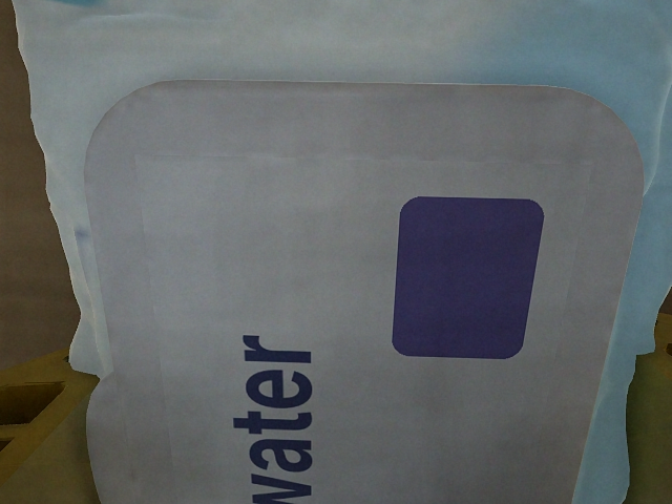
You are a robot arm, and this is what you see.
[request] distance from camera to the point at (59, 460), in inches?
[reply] Approximately 2.4 inches
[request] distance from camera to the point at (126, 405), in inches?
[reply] Approximately 2.5 inches
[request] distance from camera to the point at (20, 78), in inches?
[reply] Approximately 4.1 inches
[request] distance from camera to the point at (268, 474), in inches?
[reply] Approximately 2.6 inches
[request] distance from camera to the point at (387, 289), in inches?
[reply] Approximately 2.2 inches
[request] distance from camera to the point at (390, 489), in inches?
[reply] Approximately 2.6 inches
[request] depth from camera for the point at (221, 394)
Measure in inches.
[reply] Approximately 2.4 inches
